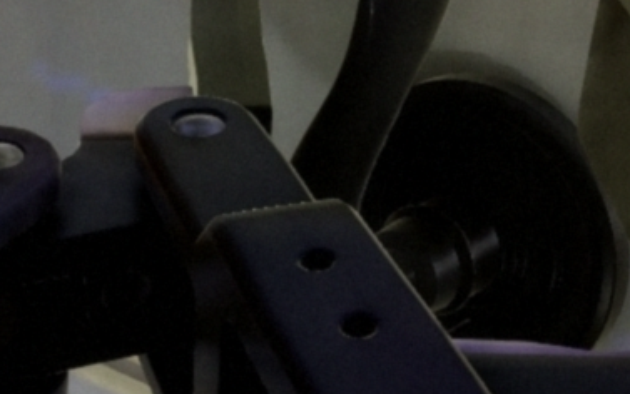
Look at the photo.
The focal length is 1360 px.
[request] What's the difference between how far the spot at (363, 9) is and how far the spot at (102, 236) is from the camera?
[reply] around 87 mm
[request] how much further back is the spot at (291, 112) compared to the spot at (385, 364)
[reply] around 214 mm
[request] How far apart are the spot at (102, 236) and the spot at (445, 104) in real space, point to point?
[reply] around 156 mm
